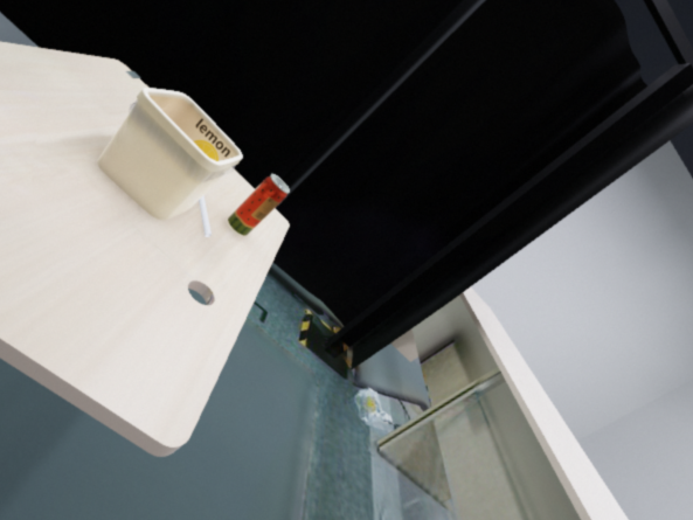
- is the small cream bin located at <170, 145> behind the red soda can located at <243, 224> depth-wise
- no
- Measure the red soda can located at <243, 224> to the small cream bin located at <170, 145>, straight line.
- roughly 25 centimeters
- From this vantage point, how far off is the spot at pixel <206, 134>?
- roughly 72 centimeters
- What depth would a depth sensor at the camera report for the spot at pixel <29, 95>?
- roughly 60 centimeters
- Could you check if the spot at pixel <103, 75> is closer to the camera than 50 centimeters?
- no
